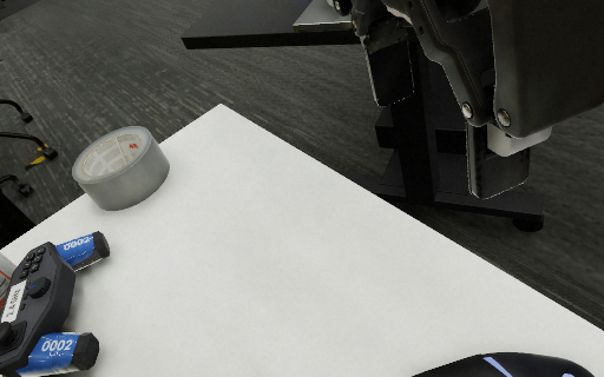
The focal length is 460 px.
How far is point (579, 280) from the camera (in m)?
1.080
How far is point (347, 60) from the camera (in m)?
2.115
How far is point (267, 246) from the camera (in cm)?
43.5
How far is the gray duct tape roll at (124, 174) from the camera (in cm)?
52.3
